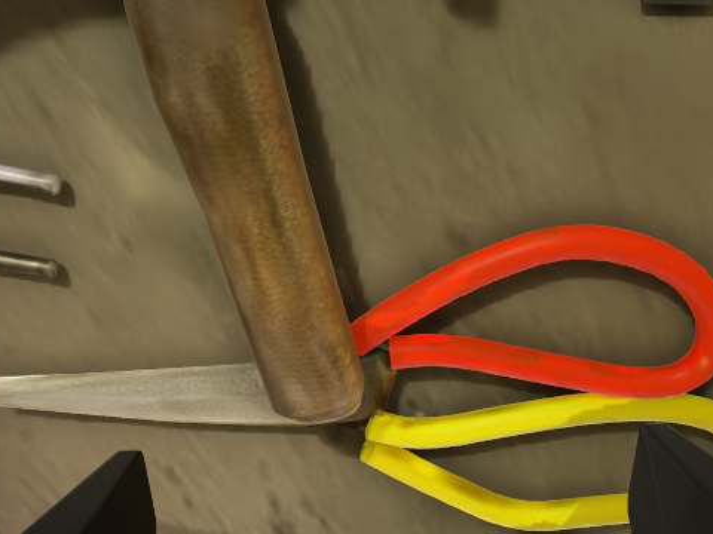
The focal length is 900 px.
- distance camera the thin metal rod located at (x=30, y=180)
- 216 mm
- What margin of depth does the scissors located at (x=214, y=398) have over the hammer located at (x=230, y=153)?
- 61 mm
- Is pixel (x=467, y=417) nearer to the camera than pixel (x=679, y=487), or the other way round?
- Pixel (x=679, y=487)
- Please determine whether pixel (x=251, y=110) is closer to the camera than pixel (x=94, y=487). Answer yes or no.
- No
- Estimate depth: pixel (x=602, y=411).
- 250 mm
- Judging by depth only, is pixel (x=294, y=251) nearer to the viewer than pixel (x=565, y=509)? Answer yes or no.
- Yes
